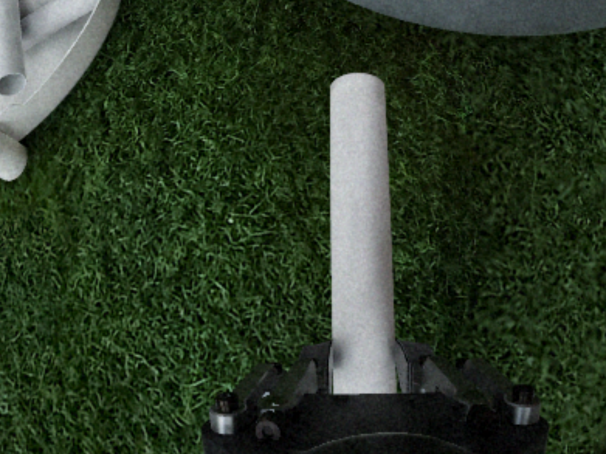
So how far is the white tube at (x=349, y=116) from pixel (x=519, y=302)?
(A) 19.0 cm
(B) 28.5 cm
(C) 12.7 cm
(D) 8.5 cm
A
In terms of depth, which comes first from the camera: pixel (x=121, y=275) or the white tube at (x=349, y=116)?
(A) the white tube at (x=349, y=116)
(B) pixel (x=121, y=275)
A
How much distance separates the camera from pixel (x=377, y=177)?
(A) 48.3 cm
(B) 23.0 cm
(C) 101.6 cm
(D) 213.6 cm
B
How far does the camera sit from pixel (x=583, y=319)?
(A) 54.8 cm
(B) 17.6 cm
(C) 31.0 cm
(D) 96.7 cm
C
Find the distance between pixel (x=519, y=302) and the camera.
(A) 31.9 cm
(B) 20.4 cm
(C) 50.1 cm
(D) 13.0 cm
A
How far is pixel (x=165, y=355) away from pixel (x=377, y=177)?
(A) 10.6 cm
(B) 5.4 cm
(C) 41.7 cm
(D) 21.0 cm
D
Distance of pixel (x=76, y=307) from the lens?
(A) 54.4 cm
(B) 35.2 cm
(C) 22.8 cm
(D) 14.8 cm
B
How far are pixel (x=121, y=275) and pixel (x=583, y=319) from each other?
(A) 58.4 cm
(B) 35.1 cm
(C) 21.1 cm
B
